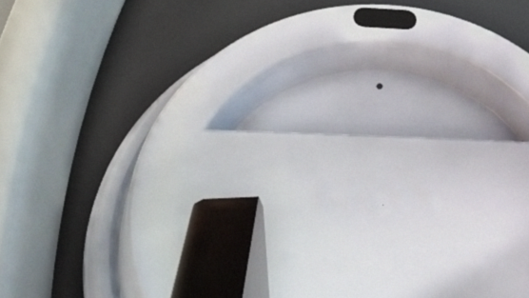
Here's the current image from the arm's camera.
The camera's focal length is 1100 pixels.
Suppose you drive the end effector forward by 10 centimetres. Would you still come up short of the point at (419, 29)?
no
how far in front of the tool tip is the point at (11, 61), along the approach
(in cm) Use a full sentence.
The along-axis distance from the fingertips to the point at (11, 61) works out to 6.3 centimetres.
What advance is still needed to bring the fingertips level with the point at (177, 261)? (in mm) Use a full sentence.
For the fingertips to be even with the point at (177, 261), the arm must advance 27 millimetres.
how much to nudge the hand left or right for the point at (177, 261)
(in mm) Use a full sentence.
Measured left/right from the fingertips, the point at (177, 261) sits 31 millimetres left.
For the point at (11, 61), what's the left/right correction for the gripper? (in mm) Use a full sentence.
The left-right offset of the point at (11, 61) with respect to the end effector is 61 millimetres left.
